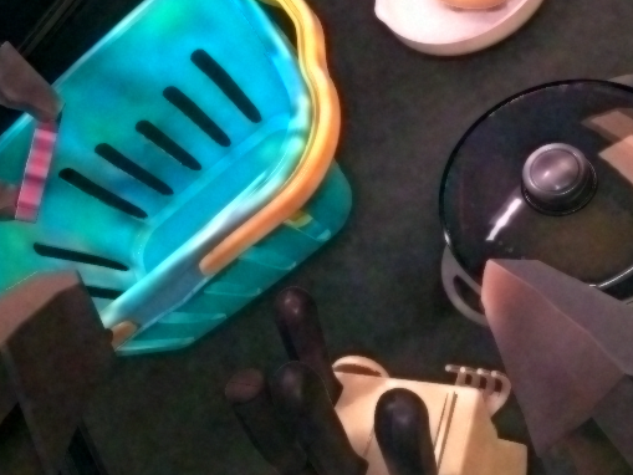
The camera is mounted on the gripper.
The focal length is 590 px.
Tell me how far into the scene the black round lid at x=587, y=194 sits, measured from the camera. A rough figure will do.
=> 26 cm
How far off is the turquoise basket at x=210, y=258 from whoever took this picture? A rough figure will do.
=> 28 cm
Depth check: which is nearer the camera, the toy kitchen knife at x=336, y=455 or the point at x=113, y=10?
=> the toy kitchen knife at x=336, y=455
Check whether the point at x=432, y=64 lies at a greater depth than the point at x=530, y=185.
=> yes
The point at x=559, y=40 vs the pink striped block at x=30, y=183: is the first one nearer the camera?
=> no
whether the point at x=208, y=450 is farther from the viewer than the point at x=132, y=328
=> yes
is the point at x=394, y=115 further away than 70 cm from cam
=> no
